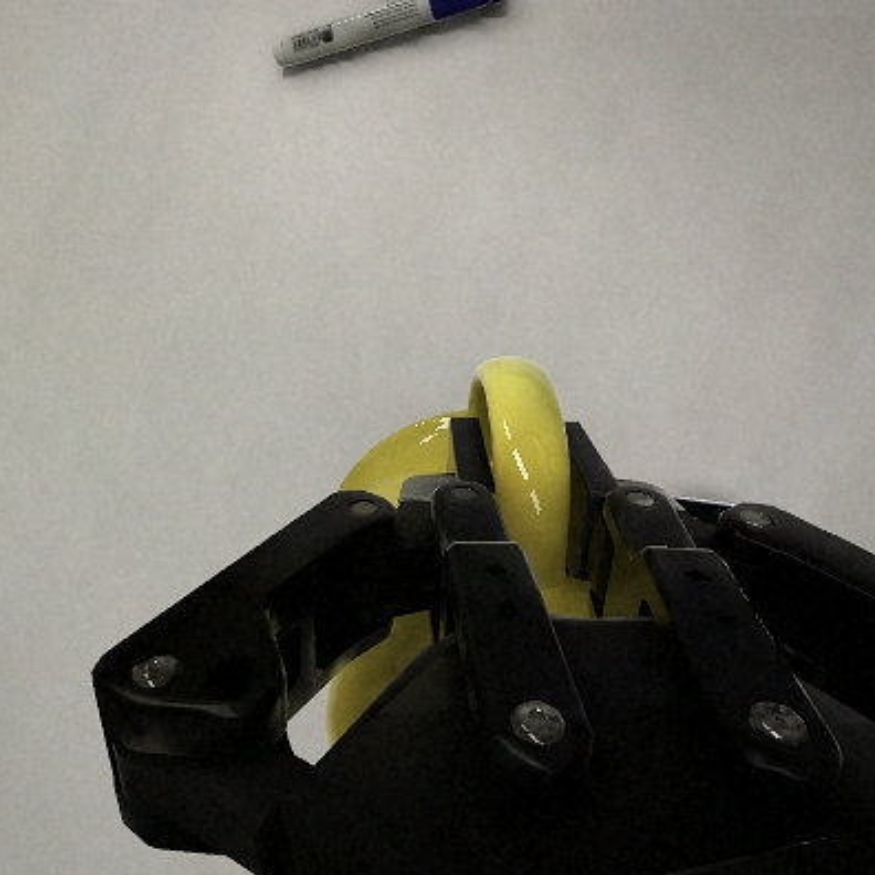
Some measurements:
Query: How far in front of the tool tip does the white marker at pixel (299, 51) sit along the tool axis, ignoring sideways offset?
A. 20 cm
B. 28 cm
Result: B
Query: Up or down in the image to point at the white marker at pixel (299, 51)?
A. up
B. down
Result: A
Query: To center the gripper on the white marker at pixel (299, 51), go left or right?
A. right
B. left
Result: B
